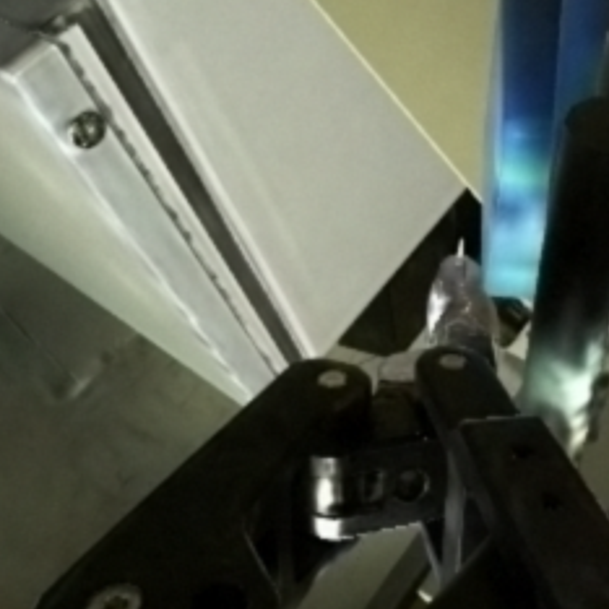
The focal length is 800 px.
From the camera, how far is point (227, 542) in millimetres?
89

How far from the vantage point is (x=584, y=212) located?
12.2 cm

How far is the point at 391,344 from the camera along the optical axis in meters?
1.322

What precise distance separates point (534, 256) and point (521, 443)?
0.346ft

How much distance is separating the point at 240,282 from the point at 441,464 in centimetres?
49.8

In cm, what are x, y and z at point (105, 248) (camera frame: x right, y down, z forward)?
(-13.4, -3.9, 56.6)

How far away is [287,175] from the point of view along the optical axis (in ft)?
1.865

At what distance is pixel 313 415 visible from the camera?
11.0 centimetres

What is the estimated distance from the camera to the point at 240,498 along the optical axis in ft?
0.313

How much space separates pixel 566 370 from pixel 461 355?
0.032m

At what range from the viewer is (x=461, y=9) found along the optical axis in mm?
301

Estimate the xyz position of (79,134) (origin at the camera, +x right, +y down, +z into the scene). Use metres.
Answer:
(-0.116, -0.090, 0.430)

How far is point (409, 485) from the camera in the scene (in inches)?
4.74

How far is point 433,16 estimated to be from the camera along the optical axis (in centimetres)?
29.6

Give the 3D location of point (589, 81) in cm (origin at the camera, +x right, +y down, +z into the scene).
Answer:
(5.6, -4.4, 15.1)
